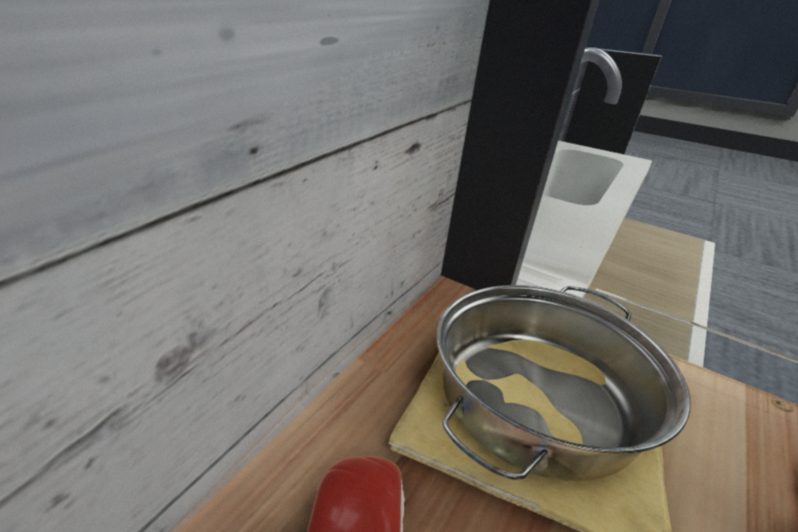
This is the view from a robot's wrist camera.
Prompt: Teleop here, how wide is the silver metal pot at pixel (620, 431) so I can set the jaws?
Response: Best guess: 96 mm.

